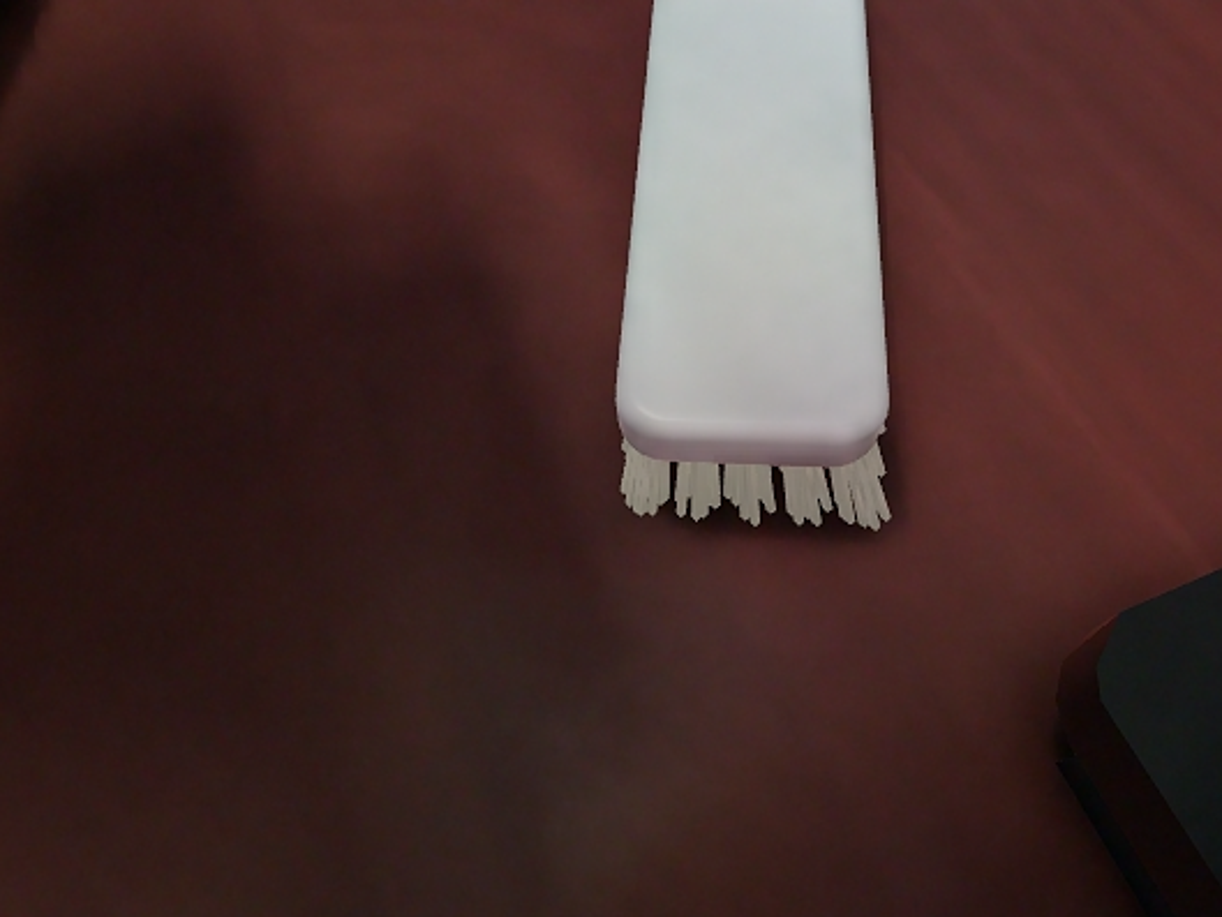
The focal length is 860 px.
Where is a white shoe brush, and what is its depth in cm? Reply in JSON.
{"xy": [786, 114], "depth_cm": 11.6}
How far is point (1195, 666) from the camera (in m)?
0.079
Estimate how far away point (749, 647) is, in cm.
10.8
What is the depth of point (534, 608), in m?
0.114
